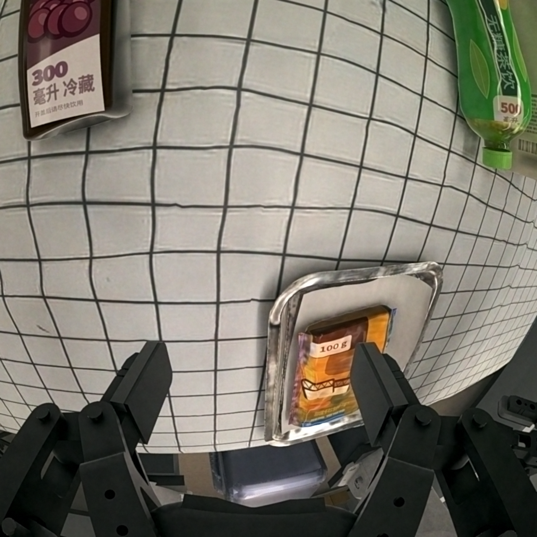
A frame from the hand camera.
### For the next grasp on the dark brown juice bottle located at column 73, row 77, shift left or shift right? Answer in JSON.
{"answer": "left"}

### Which way is the surface at column 84, row 37 from the fingertips, left or right, and how far (centimeters)? Answer in JSON. Use signs: + is right.
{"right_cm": -7.9}

### The green drink bottle located at column 490, row 86 sideways from the fingers: how far (centimeters)? Answer in JSON. Positive means right.
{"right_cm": 18.0}

### The surface at column 384, row 17: nearer than 40 centimeters to the end effector's fingertips? Answer in JSON.
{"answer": true}

### Where does the surface at column 52, row 400 sit laterally compared with the fingertips (centimeters)? Answer in JSON. Count right as positive.
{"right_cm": -23.7}

